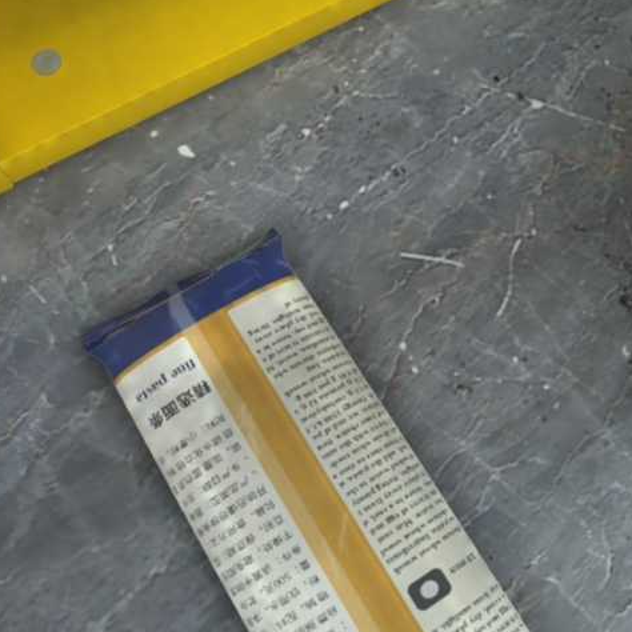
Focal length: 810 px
sensor-to-point at (195, 290) distance ... 11.0 inches
point-to-point distance the point at (78, 63)–the point at (16, 362) ... 4.5 inches
distance the point at (195, 290) to the point at (88, 18) ... 4.9 inches
camera-to-point at (78, 63) distance ... 12.4 inches
the point at (86, 358) depth from viewpoint ... 11.7 inches
the point at (88, 18) or the point at (168, 572) nearer camera ... The point at (168, 572)
